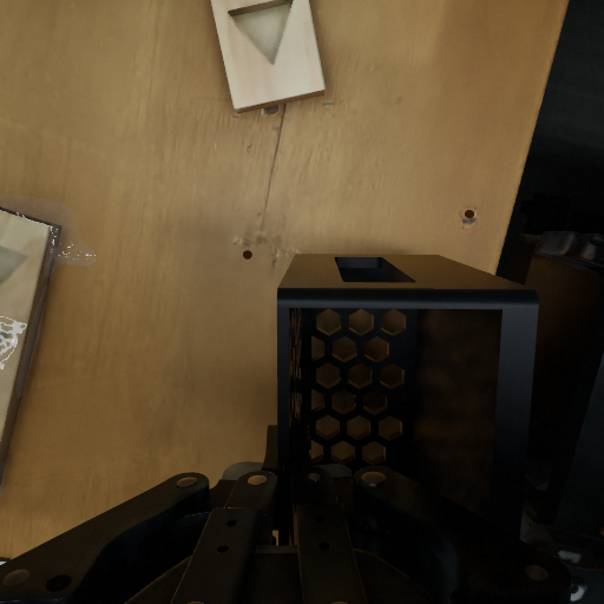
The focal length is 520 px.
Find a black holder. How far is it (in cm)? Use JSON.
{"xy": [467, 352], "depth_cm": 19.0}
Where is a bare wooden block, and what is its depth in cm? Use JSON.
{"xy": [286, 58], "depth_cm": 28.5}
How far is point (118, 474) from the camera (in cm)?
33.9
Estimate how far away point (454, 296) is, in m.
0.155
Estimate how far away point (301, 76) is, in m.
0.287
